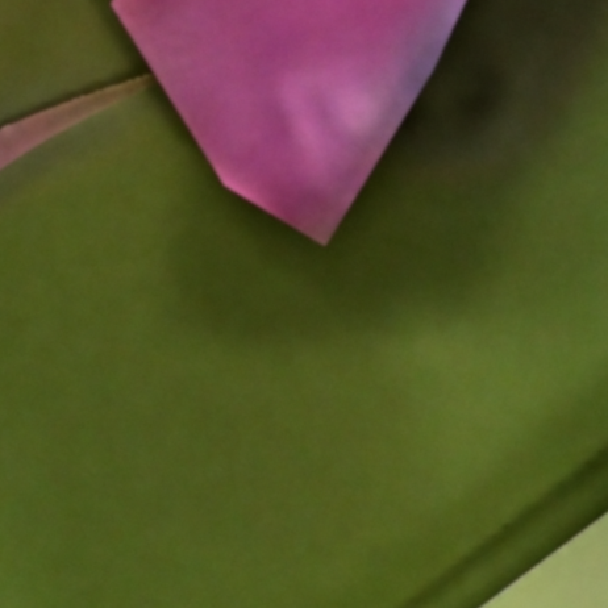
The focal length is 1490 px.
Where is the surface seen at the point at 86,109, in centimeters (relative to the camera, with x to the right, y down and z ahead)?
(-2.6, -2.3, 17.7)

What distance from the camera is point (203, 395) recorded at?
0.192 meters

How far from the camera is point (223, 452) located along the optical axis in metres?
0.194

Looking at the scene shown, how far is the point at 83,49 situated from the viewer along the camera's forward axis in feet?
0.580

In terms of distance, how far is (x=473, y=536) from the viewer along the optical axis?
20.2 centimetres

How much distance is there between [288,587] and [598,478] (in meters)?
0.045

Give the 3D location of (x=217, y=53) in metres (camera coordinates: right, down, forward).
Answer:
(-0.009, -0.027, 0.164)

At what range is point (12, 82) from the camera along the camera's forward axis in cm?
17.7

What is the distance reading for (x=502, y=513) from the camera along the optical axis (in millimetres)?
202

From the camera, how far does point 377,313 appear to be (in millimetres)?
191

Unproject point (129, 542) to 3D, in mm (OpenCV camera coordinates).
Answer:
(-23, 32, 197)

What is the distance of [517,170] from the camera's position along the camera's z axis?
0.187 m

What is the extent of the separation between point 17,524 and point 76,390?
0.067ft

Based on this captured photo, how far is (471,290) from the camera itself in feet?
0.627
